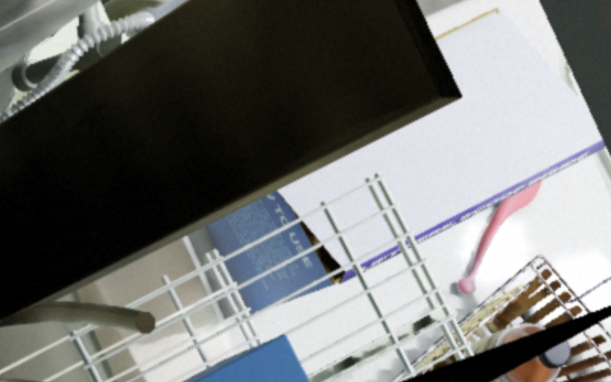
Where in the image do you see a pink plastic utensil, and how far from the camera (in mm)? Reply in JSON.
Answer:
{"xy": [508, 203], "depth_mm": 4472}

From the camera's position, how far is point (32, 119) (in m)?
3.330

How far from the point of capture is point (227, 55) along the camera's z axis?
2.953m

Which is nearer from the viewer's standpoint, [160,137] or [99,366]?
[160,137]

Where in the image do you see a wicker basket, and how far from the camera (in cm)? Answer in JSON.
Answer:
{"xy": [497, 323], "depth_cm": 445.7}

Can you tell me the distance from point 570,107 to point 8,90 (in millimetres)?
821

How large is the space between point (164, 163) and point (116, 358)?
1.175 meters

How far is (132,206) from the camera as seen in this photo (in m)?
3.224

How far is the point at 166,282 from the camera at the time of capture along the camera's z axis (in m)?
4.034

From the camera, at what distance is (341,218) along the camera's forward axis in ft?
13.552

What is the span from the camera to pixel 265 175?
298.3 cm

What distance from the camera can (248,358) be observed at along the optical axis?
11.413 feet

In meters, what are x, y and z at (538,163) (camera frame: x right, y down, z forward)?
(0.214, -0.025, 4.181)

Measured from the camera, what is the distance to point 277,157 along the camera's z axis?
295.2 cm

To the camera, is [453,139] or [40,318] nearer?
[40,318]

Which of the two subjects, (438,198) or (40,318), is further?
(438,198)

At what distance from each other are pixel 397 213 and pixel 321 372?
14.2cm

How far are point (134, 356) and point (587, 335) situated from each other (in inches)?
17.96

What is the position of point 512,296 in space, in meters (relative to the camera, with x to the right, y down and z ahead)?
(0.200, 0.101, 4.396)
